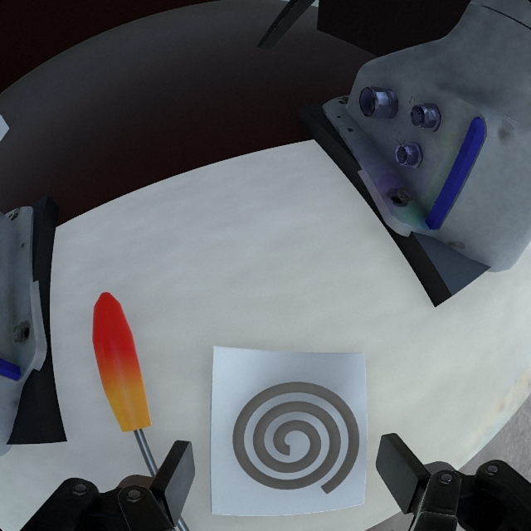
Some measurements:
need the TCP aimed at the spot at pixel (45, 366), camera frame up or down? Answer in a sentence. That's a move up.
need the TCP aimed at the spot at pixel (440, 301), camera frame up or down? Answer in a sentence. That's a move up.
need the TCP aimed at the spot at pixel (358, 385), camera frame up or down? Answer in a sentence. That's a move up.
